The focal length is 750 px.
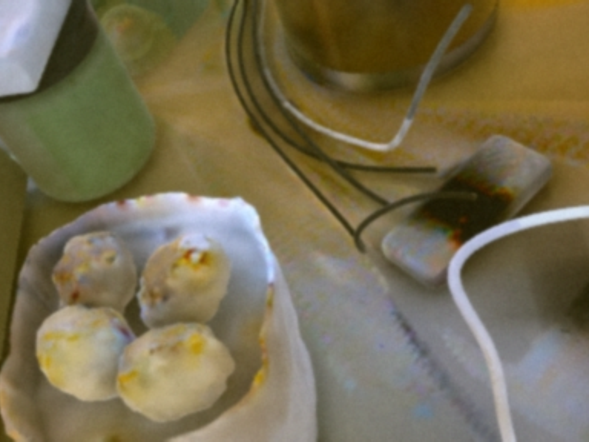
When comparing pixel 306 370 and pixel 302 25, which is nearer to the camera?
pixel 306 370

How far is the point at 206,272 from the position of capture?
0.966 feet

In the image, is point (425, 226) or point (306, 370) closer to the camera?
point (306, 370)

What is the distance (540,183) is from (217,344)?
225 mm

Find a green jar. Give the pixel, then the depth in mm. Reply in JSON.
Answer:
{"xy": [91, 112], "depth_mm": 456}

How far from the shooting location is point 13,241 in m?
0.479

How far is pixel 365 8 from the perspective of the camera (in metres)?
0.443

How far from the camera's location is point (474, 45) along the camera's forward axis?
1.614 ft

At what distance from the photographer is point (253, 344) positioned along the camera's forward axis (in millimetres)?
299

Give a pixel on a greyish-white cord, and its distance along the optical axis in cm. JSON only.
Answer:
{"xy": [460, 14], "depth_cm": 31.1}

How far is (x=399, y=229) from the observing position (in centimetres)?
41.1

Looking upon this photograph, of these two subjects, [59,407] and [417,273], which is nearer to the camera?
[59,407]

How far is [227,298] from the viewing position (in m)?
0.318

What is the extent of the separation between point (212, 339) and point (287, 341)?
0.042 meters

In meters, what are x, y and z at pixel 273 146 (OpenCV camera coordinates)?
(-0.014, -0.049, 0.490)

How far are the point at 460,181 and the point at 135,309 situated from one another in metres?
0.197

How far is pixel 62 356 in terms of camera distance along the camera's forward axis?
0.281 metres

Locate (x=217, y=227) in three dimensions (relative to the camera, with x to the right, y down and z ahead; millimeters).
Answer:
(-35, 3, 339)

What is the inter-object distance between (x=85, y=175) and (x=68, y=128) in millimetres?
41
